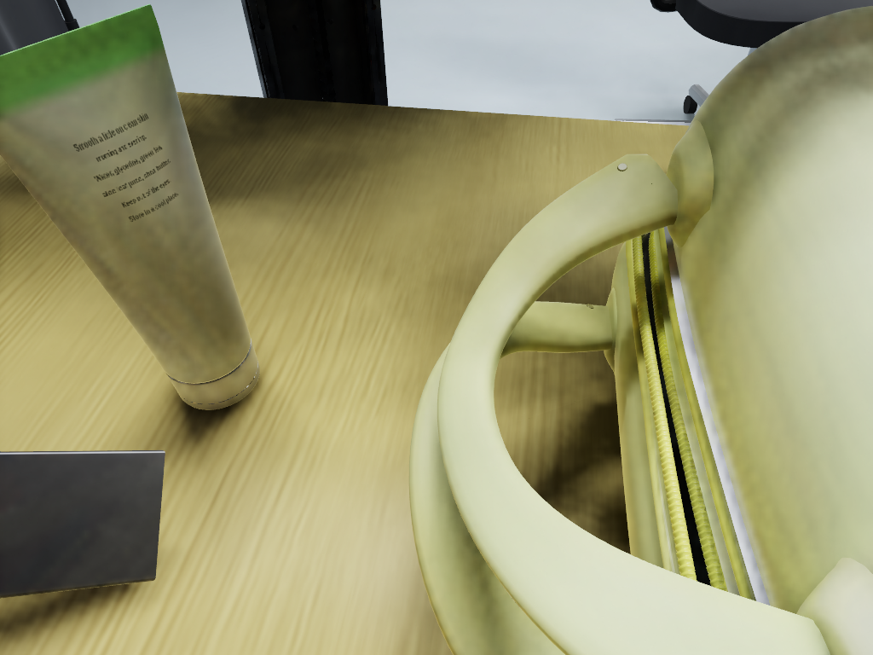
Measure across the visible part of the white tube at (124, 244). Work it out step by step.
Real size: about 12.1 cm
Edge pixels: (62, 34), (161, 367)
Apparent size = sqrt((161 - 62)^2 + (367 - 34)^2) = 347 px
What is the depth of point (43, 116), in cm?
16.8
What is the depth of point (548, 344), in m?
0.21
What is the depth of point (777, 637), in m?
0.09
